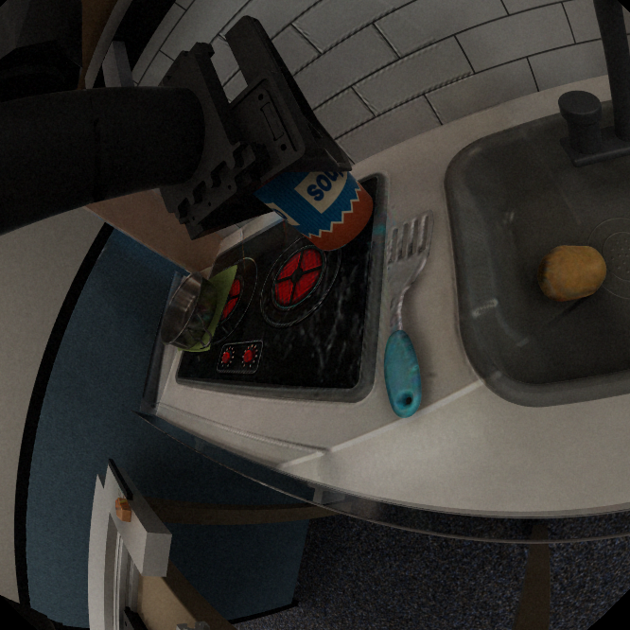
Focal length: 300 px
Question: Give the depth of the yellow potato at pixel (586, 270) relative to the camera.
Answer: 4.6 inches

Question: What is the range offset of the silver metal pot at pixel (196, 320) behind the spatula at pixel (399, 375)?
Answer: 6.4 inches

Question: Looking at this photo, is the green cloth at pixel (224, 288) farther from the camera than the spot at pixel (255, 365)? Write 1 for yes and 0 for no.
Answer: 1

